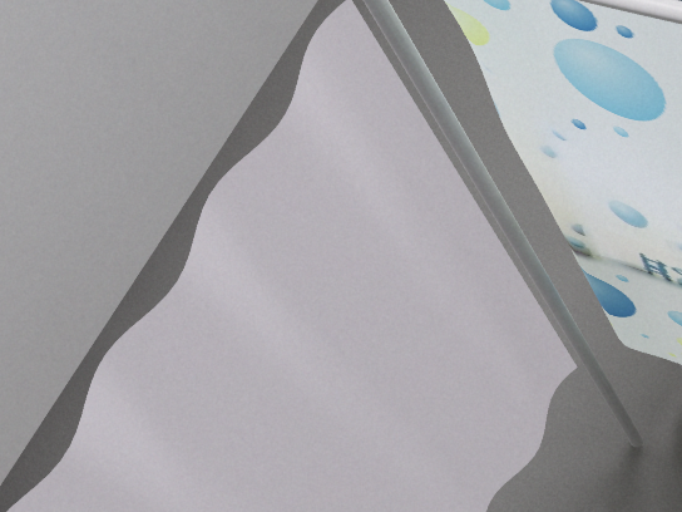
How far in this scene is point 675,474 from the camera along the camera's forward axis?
2.584m

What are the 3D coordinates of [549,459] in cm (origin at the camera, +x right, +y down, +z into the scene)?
(36.4, 35.5, 267.7)

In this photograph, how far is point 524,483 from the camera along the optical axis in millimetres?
2674

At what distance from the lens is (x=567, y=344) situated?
276.3cm

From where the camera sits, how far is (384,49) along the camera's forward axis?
321.7cm

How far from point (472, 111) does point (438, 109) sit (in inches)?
53.75

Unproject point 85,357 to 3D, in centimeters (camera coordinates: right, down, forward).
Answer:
(-52.6, 20.8, 314.5)

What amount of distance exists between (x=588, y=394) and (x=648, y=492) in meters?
0.211

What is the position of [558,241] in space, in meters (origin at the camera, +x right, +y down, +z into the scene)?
(0.404, -0.027, 2.863)

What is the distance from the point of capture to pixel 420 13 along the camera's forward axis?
3.224 meters

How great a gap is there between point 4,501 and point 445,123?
5.475 ft

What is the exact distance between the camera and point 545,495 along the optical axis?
2.651 meters

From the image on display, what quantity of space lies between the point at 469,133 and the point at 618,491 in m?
0.805

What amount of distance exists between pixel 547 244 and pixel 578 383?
290 mm

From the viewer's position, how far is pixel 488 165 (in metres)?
2.995

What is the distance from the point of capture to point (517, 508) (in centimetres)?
265.8

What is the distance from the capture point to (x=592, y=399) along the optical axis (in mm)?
2698
